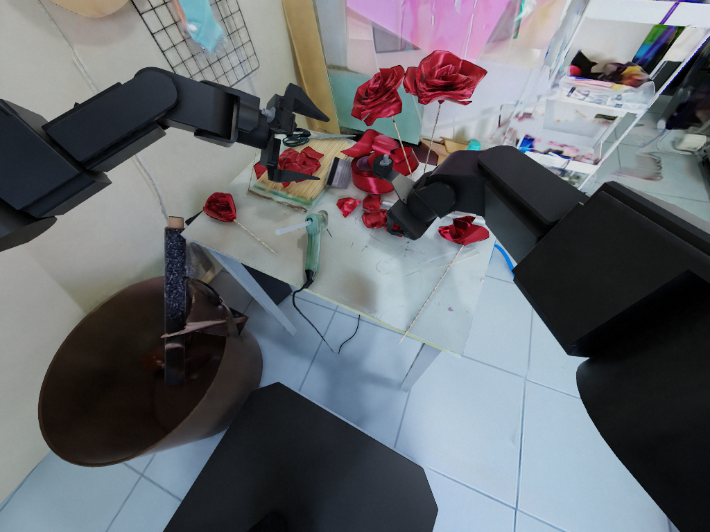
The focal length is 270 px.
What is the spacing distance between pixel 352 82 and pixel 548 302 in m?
1.498

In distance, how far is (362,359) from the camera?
109.6cm

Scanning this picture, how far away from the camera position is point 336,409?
3.315 feet

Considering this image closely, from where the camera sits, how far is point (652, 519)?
79.6cm

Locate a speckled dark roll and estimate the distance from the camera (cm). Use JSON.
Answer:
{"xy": [177, 276], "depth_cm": 89.5}

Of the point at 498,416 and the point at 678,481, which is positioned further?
the point at 498,416

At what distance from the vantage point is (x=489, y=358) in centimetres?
106.3

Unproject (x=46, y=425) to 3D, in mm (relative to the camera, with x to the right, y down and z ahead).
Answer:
(-823, 427, 711)

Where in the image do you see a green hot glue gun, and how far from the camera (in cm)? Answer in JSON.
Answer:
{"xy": [312, 226], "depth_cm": 44.9}

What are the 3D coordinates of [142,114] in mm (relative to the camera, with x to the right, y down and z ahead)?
(-264, -188, 331)

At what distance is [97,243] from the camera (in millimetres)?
874

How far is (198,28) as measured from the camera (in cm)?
81.8

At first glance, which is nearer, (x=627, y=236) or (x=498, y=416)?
(x=627, y=236)

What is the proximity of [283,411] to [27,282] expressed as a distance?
2.712ft

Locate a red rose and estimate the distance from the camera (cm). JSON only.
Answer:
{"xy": [382, 91], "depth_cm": 37.1}

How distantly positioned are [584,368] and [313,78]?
149.5 cm

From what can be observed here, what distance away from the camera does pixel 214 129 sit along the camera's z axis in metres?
0.377

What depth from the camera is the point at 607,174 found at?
5.001 ft

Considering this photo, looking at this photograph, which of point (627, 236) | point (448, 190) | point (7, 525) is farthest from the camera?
point (7, 525)

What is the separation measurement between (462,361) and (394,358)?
0.891ft
